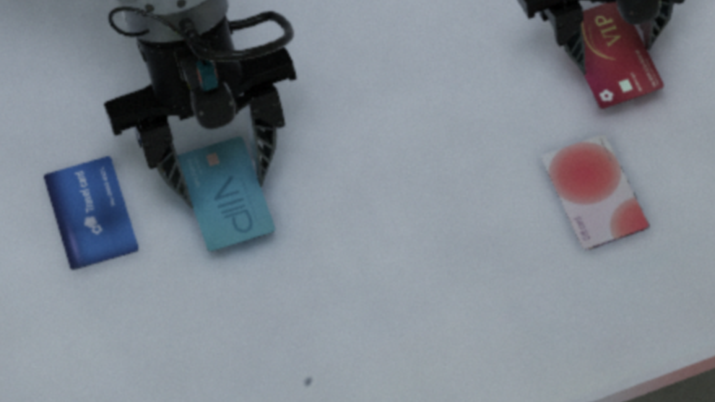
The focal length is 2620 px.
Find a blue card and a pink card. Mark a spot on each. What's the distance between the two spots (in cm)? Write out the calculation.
Blue card: pixel (95, 209), depth ≈ 200.4 cm
Pink card: pixel (603, 218), depth ≈ 198.6 cm
Gap across the image ≈ 38.8 cm
Depth gap = 200.4 - 198.6 = 1.8 cm
Total distance = √(gap across the image² + depth gap²) = √(38.8² + 1.8²) = 38.8 cm
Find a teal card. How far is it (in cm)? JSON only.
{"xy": [218, 170], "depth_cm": 200.0}
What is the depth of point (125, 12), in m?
1.880
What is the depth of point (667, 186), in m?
2.003
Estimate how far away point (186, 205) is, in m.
2.006
